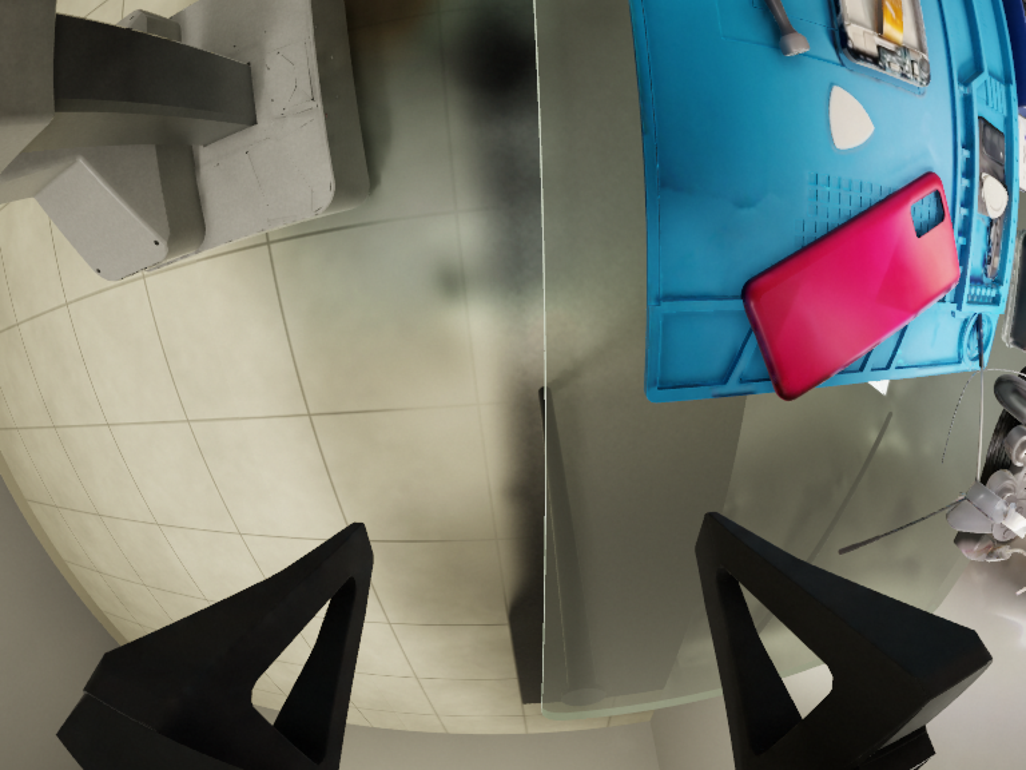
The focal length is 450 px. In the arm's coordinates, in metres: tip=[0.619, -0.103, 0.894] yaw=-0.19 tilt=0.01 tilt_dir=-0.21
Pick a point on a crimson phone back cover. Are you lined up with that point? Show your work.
Crimson phone back cover: at (881, 280)
Spot straight below the gripper: (515, 228)
Offset right in the picture ≈ 0.196 m
Offset up in the picture ≈ 0.055 m, ignoring height (the point only appears below the landing spot because of the viewpoint)
Picture right, in the arm's axes = (cos(yaw), sin(yaw)) = (cos(-0.19), sin(-0.19)) = (0.982, -0.189)
Picture up, in the arm's axes = (-sin(yaw), cos(yaw)) = (0.189, 0.982)
Move = offset right × picture right + offset up × picture up = 0.196 × (0.982, -0.189) + 0.055 × (0.189, 0.982) = (0.203, 0.017) m
Target = tip + move = (0.619, -0.103) + (0.203, 0.017) = (0.822, -0.086) m
Length of the move = √(0.203² + 0.017²) = 0.204 m
Lined up (within 0.02 m)? 0.204 ≥ 0.02, so no
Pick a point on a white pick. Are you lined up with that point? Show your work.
White pick: at (859, 126)
Spot straight below the gripper: (515, 228)
Offset right in the picture ≈ 0.176 m
Offset up in the picture ≈ 0.137 m
Picture right, in the arm's axes = (cos(yaw), sin(yaw)) = (cos(-0.19), sin(-0.19)) = (0.982, -0.189)
Picture up, in the arm's axes = (-sin(yaw), cos(yaw)) = (0.189, 0.982)
Move = offset right × picture right + offset up × picture up = 0.176 × (0.982, -0.189) + 0.137 × (0.189, 0.982) = (0.199, 0.101) m
Target = tip + move = (0.619, -0.103) + (0.199, 0.101) = (0.818, -0.002) m
Length of the move = √(0.199² + 0.101²) = 0.223 m
Lined up (within 0.02 m)? 0.223 ≥ 0.02, so no
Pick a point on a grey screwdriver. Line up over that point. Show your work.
Grey screwdriver: at (786, 43)
Spot straight below the gripper: (515, 228)
Offset right in the picture ≈ 0.122 m
Offset up in the picture ≈ 0.165 m
Picture right, in the arm's axes = (cos(yaw), sin(yaw)) = (cos(-0.19), sin(-0.19)) = (0.982, -0.189)
Picture up, in the arm's axes = (-sin(yaw), cos(yaw)) = (0.189, 0.982)
Move = offset right × picture right + offset up × picture up = 0.122 × (0.982, -0.189) + 0.165 × (0.189, 0.982) = (0.151, 0.139) m
Target = tip + move = (0.619, -0.103) + (0.151, 0.139) = (0.770, 0.036) m
Length of the move = √(0.151² + 0.139²) = 0.205 m
Lined up before moving (within 0.02 m)? 0.205 ≥ 0.02, so no
